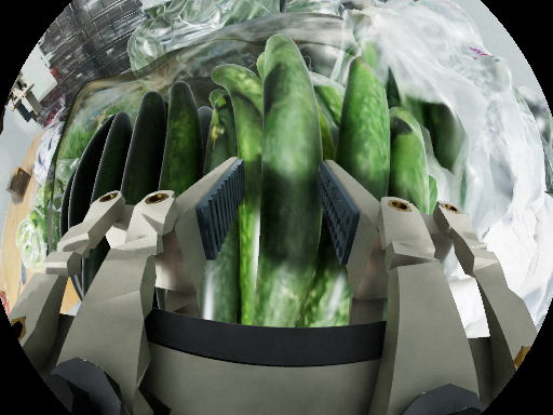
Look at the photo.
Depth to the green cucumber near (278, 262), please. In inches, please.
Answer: That's 4.2 in.
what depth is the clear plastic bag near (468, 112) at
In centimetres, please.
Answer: Around 7.2 cm.
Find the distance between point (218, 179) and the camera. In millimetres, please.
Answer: Around 69 mm.
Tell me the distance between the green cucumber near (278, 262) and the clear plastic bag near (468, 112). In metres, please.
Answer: Just about 0.149 m.
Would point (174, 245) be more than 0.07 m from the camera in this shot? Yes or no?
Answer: No.
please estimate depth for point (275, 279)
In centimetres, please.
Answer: I'd say 10.7 cm.
